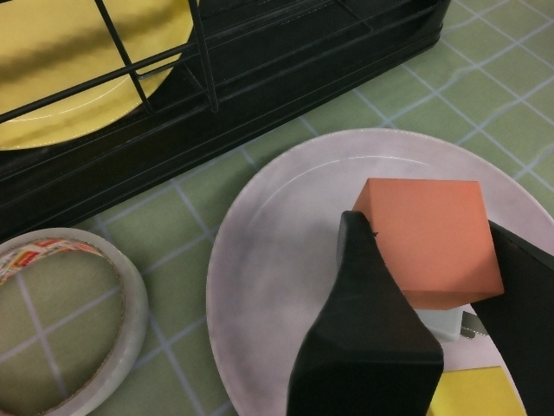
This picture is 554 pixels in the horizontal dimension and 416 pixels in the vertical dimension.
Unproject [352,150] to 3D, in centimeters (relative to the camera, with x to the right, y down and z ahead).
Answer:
(4.7, -3.6, 21.2)

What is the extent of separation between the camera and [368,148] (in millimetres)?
212

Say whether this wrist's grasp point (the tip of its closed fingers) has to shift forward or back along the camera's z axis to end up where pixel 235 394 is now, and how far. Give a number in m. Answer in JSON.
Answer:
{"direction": "forward", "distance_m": 0.021}

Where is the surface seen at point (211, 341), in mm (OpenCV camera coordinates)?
(-28, 58, 150)

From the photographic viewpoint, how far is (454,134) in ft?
0.760

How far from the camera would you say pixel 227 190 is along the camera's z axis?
210 millimetres

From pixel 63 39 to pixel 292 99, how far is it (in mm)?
130

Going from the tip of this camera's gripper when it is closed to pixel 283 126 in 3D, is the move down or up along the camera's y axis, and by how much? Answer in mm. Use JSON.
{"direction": "up", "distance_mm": 65}

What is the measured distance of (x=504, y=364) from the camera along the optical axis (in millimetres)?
164

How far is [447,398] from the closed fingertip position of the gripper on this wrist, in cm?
6.3

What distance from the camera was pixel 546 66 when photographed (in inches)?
10.33

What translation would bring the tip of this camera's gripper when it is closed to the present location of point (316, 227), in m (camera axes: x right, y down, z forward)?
(-0.023, 0.001, 0.074)

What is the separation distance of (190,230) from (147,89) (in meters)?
0.093

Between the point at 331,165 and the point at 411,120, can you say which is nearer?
the point at 331,165

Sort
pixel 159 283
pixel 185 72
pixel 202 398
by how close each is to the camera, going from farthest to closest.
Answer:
pixel 185 72
pixel 159 283
pixel 202 398

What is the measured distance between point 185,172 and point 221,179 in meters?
0.023

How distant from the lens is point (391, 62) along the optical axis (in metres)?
0.249

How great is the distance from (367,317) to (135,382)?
0.146m

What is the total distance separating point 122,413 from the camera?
0.157 meters

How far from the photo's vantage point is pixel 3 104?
0.190 m

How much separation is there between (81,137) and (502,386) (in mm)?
247

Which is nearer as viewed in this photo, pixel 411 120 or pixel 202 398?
pixel 202 398

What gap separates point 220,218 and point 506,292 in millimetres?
144

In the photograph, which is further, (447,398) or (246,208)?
(246,208)

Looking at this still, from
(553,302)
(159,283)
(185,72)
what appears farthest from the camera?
(185,72)

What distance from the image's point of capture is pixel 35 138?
0.199 metres

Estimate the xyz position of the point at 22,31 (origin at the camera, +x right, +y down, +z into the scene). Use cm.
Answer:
(-12.5, -8.7, 17.0)
